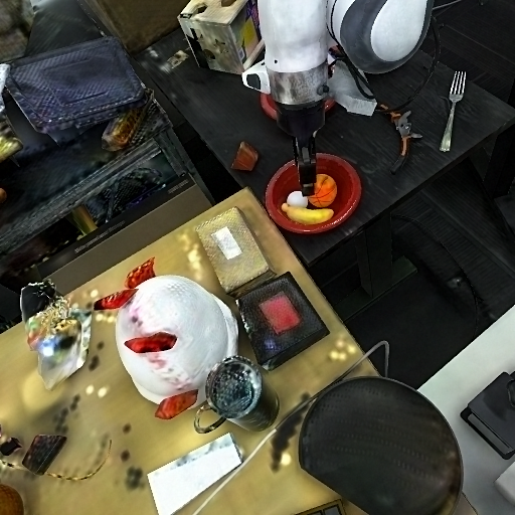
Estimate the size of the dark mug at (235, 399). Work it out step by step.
Real span ~ 9.0 cm
Endpoints: (234, 356), (237, 424)
Span in the image = sqrt((237 - 234)**2 + (424 - 356)**2) = 68 px
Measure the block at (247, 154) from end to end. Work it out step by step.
Real span ~ 5.2 cm
Endpoints: (241, 169), (251, 146)
Span in the image = sqrt((251 - 241)**2 + (169 - 146)**2) = 25 px
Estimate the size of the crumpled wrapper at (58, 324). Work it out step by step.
Real span ~ 17.9 cm
Endpoints: (48, 278), (69, 374)
Span in the image = sqrt((69 - 48)**2 + (374 - 278)**2) = 98 px
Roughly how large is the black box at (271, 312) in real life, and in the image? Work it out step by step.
Real span ~ 12.2 cm
Endpoints: (256, 289), (297, 353)
Span in the image = sqrt((297 - 256)**2 + (353 - 289)**2) = 76 px
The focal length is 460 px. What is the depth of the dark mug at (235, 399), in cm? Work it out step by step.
Distance = focal length * real span / span in the image = 460 * 9.0 / 68 = 60.9 cm
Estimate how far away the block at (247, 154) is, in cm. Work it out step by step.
Distance = focal length * real span / span in the image = 460 * 5.2 / 25 = 95.7 cm
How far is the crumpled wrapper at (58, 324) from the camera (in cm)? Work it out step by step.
Distance = focal length * real span / span in the image = 460 * 17.9 / 98 = 84.0 cm
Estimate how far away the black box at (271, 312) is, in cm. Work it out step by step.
Distance = focal length * real span / span in the image = 460 * 12.2 / 76 = 73.8 cm
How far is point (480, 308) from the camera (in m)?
1.422
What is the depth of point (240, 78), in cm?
111.7
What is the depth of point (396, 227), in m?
1.628
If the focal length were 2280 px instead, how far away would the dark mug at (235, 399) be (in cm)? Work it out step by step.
Distance = focal length * real span / span in the image = 2280 * 9.0 / 68 = 301.8 cm
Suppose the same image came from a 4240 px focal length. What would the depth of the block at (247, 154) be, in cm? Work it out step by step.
Distance = focal length * real span / span in the image = 4240 * 5.2 / 25 = 881.9 cm
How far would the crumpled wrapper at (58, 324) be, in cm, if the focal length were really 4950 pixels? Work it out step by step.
Distance = focal length * real span / span in the image = 4950 * 17.9 / 98 = 904.1 cm
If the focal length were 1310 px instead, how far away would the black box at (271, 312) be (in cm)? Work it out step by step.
Distance = focal length * real span / span in the image = 1310 * 12.2 / 76 = 210.3 cm
